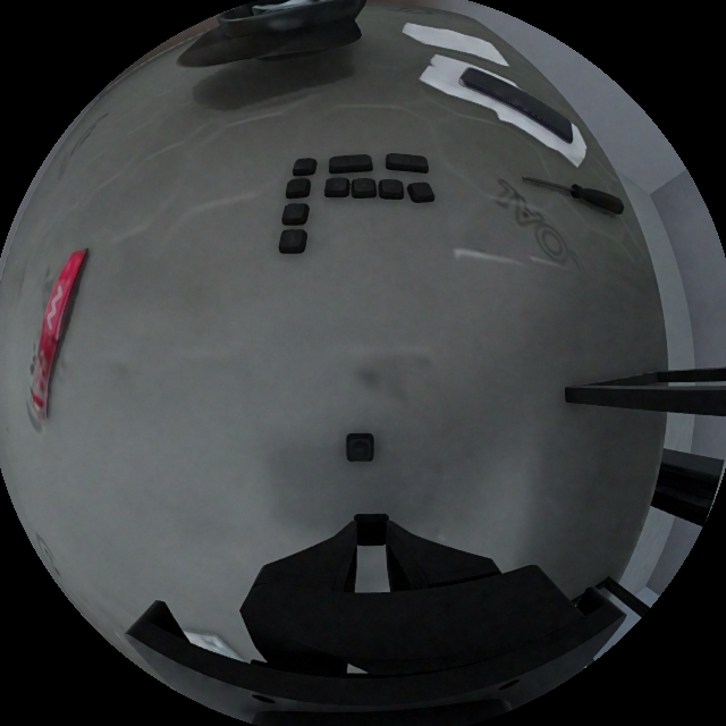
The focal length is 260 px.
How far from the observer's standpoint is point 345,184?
6.29 inches

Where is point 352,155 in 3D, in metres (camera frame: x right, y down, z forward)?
(-0.009, -0.165, 0.162)

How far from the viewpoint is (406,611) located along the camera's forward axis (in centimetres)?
3.5

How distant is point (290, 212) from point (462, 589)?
210 mm

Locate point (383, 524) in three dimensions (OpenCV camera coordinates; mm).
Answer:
(10, 79, 110)

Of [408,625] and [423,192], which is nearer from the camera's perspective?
[408,625]

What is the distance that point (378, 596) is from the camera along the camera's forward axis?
39 millimetres

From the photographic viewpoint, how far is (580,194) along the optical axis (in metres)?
0.157

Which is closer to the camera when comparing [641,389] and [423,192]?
[641,389]

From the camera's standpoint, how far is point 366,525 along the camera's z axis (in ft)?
0.360

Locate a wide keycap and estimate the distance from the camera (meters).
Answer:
(349, 167), 0.162 meters

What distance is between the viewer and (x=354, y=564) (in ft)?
0.300

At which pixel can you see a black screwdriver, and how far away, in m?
(593, 196), 0.154 m

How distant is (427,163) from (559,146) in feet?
0.711

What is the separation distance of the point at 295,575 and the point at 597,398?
0.625 feet

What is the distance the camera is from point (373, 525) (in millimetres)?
110

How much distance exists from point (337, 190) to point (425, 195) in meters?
0.065

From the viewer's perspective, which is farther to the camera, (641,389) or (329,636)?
(641,389)

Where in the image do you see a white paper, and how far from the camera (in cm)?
(450, 85), 17.6 cm

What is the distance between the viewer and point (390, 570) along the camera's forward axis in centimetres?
8.8
